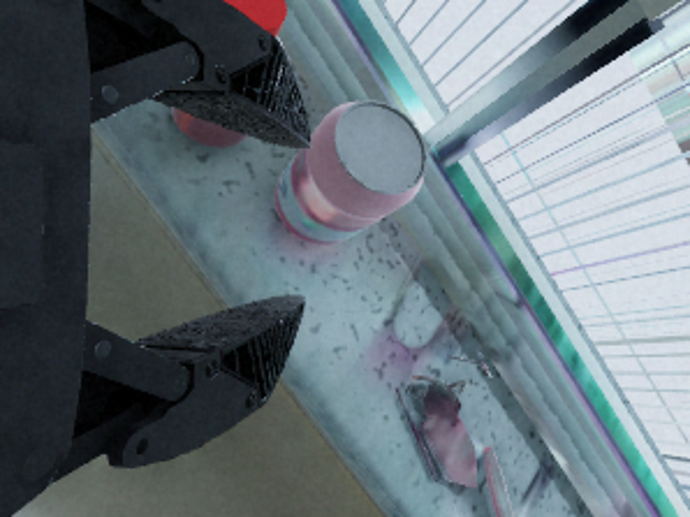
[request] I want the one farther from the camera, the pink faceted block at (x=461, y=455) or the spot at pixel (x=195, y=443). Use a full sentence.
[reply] Between the pink faceted block at (x=461, y=455) and the spot at pixel (x=195, y=443), the greater distance from the camera belongs to the pink faceted block at (x=461, y=455).
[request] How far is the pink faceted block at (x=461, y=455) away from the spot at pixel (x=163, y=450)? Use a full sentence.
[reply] From the pink faceted block at (x=461, y=455) to the spot at pixel (x=163, y=450) it is 26.7 centimeters.
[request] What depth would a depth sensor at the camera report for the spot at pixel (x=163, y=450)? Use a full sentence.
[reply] Seen from the camera, the spot at pixel (x=163, y=450) lies at a depth of 12.4 centimeters.
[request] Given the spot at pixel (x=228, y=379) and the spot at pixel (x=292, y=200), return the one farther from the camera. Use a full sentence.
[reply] As for the spot at pixel (x=228, y=379) and the spot at pixel (x=292, y=200), the farther away is the spot at pixel (x=292, y=200).
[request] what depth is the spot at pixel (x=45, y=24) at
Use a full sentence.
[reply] The distance between the lens and the spot at pixel (x=45, y=24) is 7.4 centimeters.
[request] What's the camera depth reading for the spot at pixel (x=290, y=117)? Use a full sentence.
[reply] Seen from the camera, the spot at pixel (x=290, y=117) lies at a depth of 16.7 centimeters.
